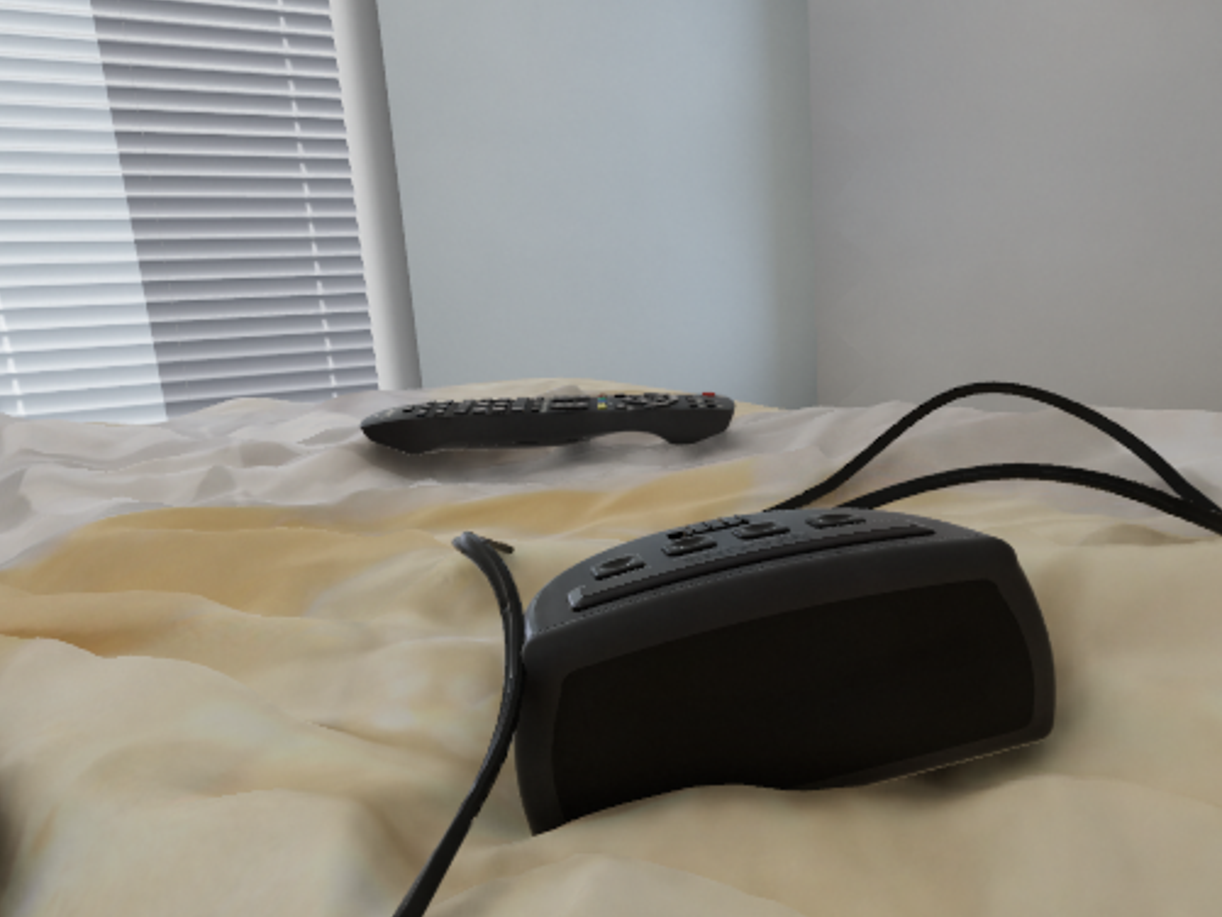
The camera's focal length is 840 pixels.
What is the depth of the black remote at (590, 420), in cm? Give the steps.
Physical span ~ 20.1 cm
Edge pixels: (361, 427), (734, 417)
Apparent span = sqrt((734 - 361)**2 + (427 - 417)**2) = 373 px
Distance from the camera = focal length * physical span / apparent span = 840 * 20.1 / 373 = 45.3 cm
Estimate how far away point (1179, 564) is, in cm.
17.1
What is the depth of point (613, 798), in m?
0.143
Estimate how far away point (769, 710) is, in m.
0.145
